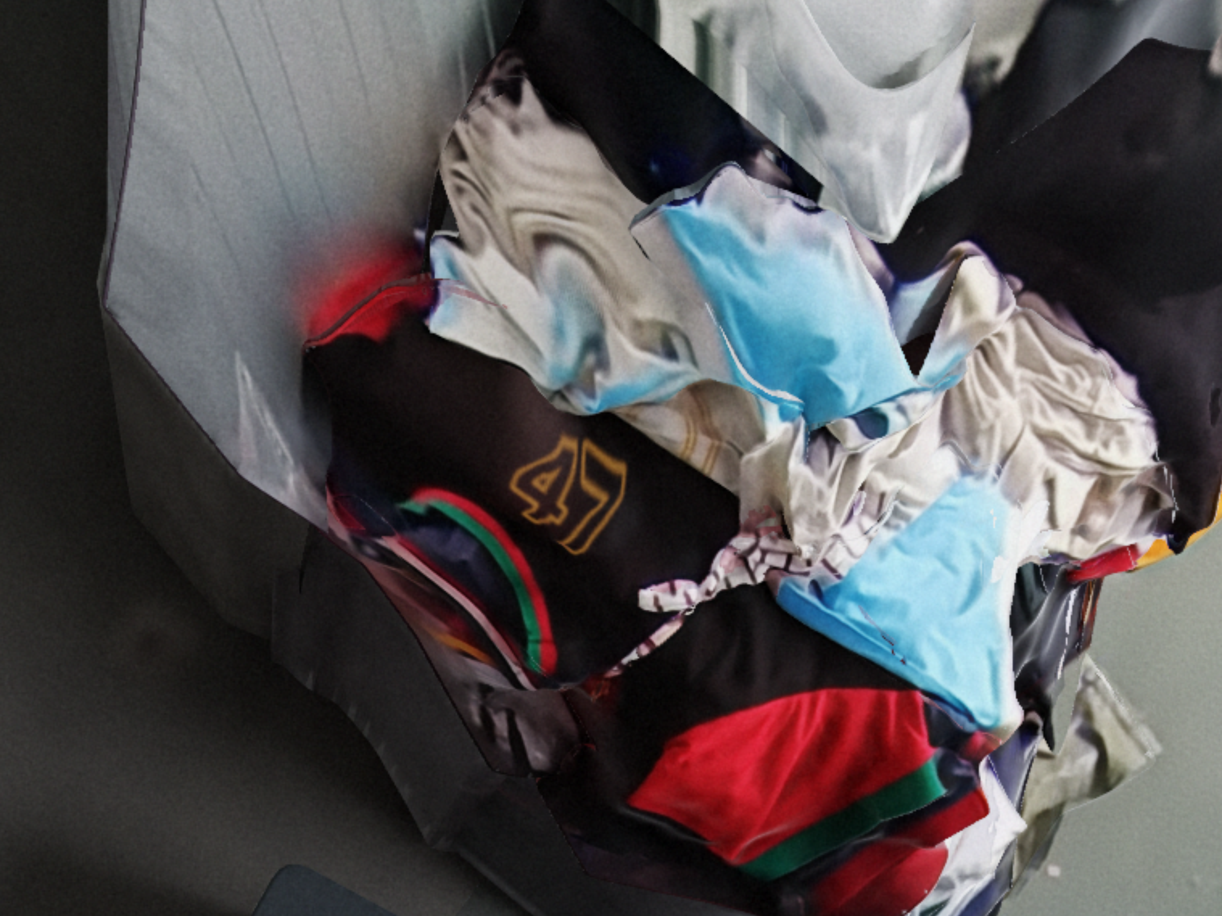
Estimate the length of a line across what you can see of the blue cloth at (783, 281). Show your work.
Real size ≈ 21.4 cm
Endpoints: (695, 181), (890, 403)
Size in pixels = √((890 − 695)² + (403 − 181)²) = 295 px
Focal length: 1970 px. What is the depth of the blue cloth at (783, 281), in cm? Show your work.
Distance from the camera = focal length × real size ÷ size in pixels = 1970 × 21.4 ÷ 295 = 142.9 cm
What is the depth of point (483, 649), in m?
1.485
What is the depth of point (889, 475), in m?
1.476
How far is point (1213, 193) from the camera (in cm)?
160.3
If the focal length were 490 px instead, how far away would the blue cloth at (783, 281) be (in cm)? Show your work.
Distance from the camera = focal length × real size ÷ size in pixels = 490 × 21.4 ÷ 295 = 35.5 cm
